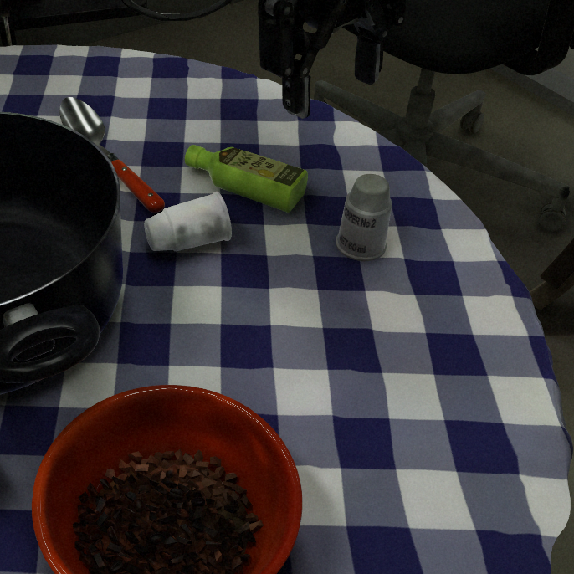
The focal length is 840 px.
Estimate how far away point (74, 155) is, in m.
0.718
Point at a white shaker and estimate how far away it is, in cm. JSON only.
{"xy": [165, 234], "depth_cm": 72.6}
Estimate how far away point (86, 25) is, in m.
2.510
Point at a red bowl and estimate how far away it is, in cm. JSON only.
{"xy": [250, 438], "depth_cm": 55.2}
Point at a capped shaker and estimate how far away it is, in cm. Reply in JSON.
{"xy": [368, 233], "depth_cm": 72.3}
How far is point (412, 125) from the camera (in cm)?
188.8
